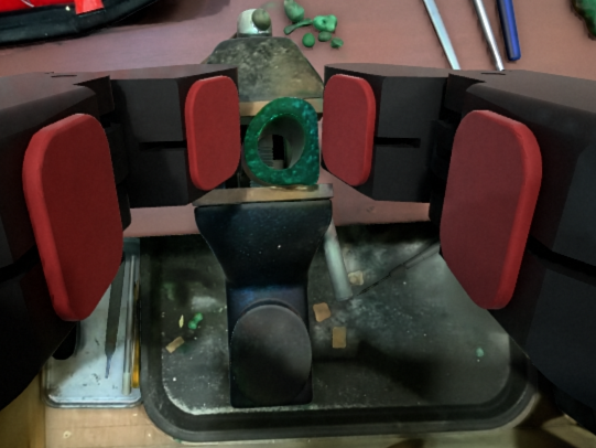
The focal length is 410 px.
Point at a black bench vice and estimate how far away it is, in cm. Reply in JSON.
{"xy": [249, 232], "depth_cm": 17.7}
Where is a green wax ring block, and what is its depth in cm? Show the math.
Pixel: (294, 118)
Endpoints: (280, 97), (280, 186)
Apparent size = 186 - 97 = 89 px
Actual size: about 3.5 cm
Distance = focal length * actual size / apparent size = 410 * 3.5 / 89 = 16.1 cm
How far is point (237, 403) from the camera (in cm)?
19.7
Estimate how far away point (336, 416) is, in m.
0.458
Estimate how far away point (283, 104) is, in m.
0.148
